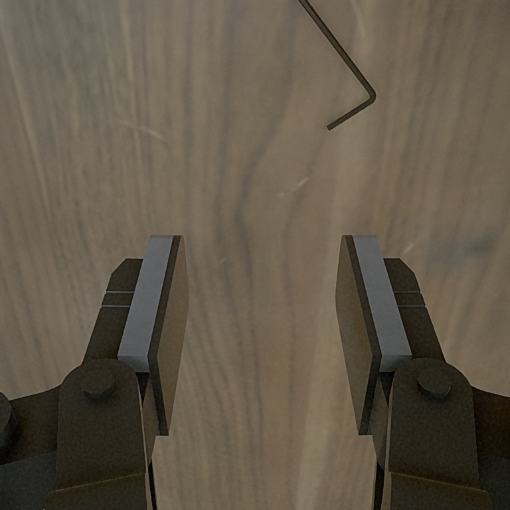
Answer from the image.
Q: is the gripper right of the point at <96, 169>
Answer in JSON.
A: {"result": true}
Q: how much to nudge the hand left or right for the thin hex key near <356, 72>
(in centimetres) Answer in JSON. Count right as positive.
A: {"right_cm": 3}
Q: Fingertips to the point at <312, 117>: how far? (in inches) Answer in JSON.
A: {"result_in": 3}
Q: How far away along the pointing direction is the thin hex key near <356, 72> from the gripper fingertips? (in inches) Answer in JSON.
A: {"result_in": 3}
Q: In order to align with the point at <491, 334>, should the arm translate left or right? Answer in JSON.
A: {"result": "right"}
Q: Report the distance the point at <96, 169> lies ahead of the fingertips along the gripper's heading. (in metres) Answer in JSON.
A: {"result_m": 0.09}
